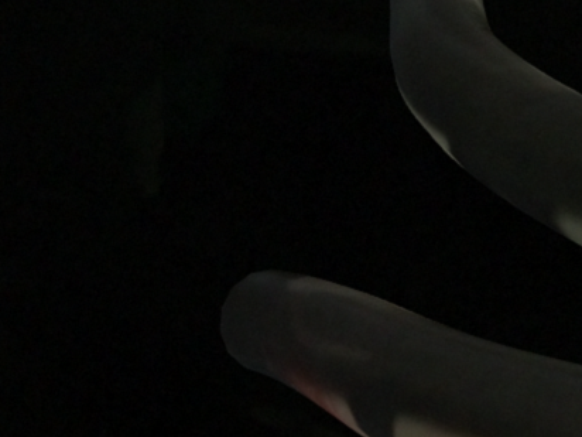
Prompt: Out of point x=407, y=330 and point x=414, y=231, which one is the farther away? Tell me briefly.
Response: I'd go with point x=414, y=231.

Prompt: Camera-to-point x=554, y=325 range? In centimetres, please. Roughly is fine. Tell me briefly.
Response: I'd say 43 cm.

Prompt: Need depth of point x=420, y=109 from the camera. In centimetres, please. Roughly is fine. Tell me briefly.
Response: That's 32 cm.

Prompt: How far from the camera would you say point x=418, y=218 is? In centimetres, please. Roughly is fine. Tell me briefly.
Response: Approximately 44 cm.

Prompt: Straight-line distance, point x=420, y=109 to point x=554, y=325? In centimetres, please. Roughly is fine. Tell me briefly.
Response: roughly 14 cm

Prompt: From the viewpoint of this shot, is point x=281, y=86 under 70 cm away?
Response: Yes

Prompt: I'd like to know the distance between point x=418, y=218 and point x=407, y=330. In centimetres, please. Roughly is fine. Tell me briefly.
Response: I get 11 cm.

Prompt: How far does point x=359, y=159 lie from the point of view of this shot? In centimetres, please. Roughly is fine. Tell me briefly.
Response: The depth is 44 cm.

